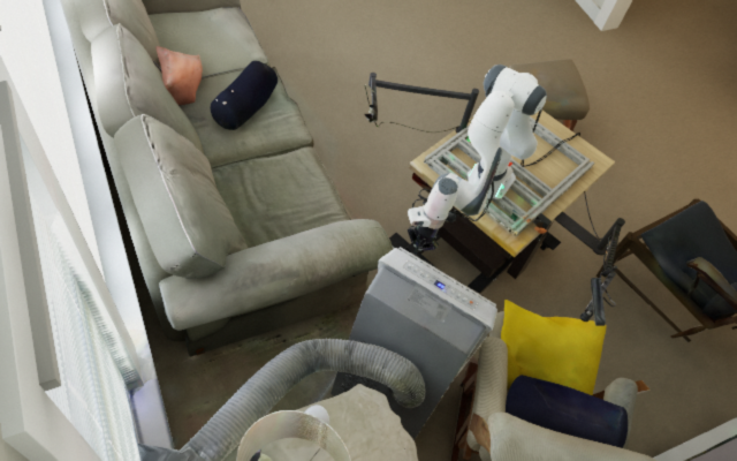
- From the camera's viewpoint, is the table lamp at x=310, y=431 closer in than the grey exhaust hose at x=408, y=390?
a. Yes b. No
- a.
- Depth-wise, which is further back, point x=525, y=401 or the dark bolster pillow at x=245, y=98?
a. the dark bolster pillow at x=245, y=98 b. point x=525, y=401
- a.
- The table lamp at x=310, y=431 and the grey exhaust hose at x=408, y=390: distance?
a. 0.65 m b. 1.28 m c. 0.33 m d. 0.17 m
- a.
